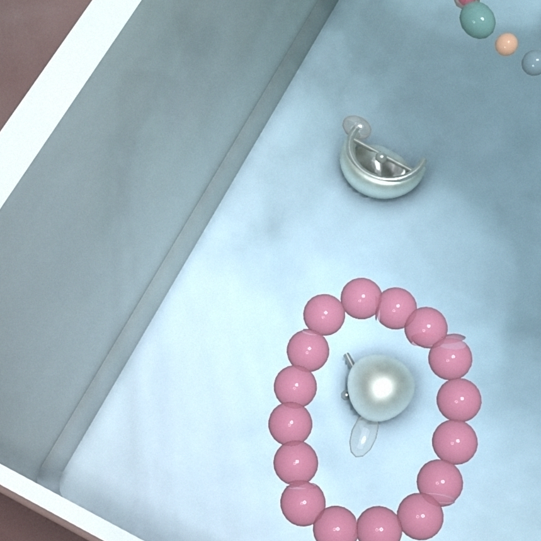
the colourful charm bracelet at pixel column 469, row 17 vs the pink bead bracelet at pixel column 418, row 329 closest: pink bead bracelet
depth at the silver crescent earring at pixel column 373, row 176 (millimeters): 288
depth of the large pearl jewellery at pixel column 383, row 387 (millimeters): 256
range to the point at column 217, row 310 (millimeters): 283
the large pearl jewellery at pixel column 383, row 387 / the colourful charm bracelet at pixel column 469, row 17 distance (millimeters): 131
dist the point at column 234, row 494 to the silver crescent earring at pixel column 373, row 176 (millimeters): 104
the point at column 234, row 494 z distance from camera (millimeters): 260
farther target (the point at column 20, row 140, the point at column 233, row 382): point at column 233, row 382
